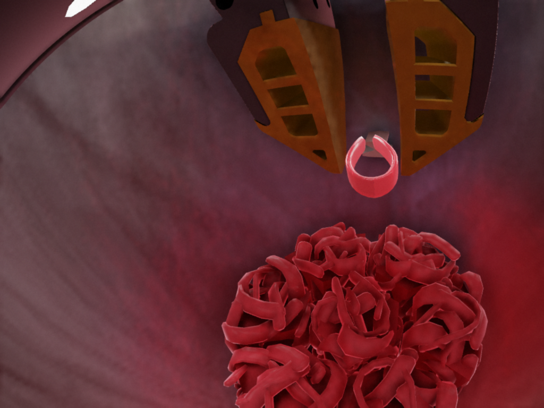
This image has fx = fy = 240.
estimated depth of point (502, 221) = 74 mm.
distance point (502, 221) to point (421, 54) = 89 mm.
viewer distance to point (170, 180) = 105 mm.
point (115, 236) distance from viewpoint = 74 mm.
